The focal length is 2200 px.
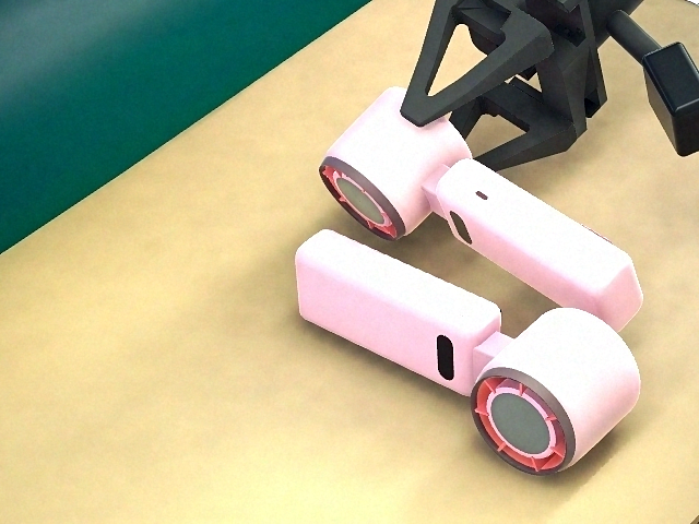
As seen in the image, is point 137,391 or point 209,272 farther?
point 209,272

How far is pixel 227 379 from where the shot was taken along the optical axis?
3.511 ft

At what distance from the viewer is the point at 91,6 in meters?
1.398

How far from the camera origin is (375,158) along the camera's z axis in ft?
3.589

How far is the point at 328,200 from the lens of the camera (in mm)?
1182

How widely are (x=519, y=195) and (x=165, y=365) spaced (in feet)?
0.627

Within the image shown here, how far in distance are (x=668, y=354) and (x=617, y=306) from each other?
0.048 m

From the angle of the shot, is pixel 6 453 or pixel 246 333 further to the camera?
pixel 246 333

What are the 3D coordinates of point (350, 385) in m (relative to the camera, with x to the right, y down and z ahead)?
(0.000, 0.060, 1.065)

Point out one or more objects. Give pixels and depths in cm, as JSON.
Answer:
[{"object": "pink fan", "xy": [380, 159], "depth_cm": 109.3}]

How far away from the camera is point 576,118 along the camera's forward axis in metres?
1.157

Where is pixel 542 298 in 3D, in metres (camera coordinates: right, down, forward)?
(0.097, 0.018, 1.113)

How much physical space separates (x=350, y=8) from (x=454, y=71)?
0.142 m

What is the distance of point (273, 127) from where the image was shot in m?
1.233

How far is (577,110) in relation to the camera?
3.790 feet

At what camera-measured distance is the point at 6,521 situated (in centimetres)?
99.1

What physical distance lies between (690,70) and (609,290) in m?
0.133

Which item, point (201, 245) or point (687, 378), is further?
point (201, 245)
